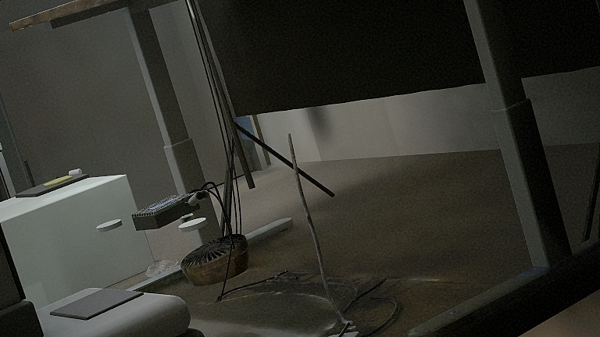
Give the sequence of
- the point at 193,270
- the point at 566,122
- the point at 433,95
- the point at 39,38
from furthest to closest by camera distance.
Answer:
1. the point at 39,38
2. the point at 433,95
3. the point at 566,122
4. the point at 193,270

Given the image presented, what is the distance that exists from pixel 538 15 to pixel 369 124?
1885 mm

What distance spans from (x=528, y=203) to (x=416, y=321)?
1.145 feet

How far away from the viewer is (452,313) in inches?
100.63

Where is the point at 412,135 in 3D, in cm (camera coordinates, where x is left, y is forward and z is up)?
(-41.4, 463.6, 12.2)

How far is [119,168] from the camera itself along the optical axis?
5.054 meters

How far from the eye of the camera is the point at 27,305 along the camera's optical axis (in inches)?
104.99

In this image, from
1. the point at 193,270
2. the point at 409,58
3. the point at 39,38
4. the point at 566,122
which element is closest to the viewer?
the point at 409,58

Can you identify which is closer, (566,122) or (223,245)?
(223,245)

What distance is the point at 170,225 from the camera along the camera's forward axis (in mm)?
4719

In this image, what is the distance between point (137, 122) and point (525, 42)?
2.407 metres

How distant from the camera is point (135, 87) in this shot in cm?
510.7

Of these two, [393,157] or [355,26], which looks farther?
[393,157]

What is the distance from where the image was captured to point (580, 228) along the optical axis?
303.2 cm

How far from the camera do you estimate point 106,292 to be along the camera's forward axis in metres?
2.908

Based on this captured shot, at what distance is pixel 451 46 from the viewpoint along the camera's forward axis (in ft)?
10.604

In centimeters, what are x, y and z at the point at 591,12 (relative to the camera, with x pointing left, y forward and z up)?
(-66.0, 284.3, 35.3)

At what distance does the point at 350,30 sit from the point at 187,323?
45.29 inches

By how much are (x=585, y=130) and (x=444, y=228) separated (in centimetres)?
78.1

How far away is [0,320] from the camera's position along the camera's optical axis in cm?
263.0

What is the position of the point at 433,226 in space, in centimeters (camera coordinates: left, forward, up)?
(-36.9, 348.6, -16.1)

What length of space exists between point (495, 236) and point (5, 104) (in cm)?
232.0

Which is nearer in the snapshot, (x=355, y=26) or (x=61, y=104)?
(x=355, y=26)
